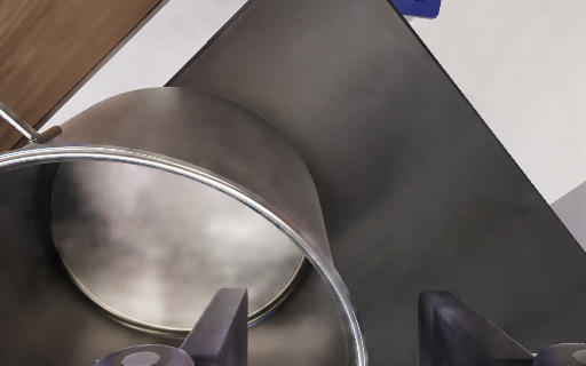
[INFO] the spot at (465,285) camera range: 17 centimeters.
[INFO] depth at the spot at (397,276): 16 centimeters.
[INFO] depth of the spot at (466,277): 17 centimeters.
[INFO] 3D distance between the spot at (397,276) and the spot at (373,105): 6 centimeters.
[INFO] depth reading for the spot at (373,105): 14 centimeters.
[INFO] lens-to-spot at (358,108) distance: 14 centimeters.
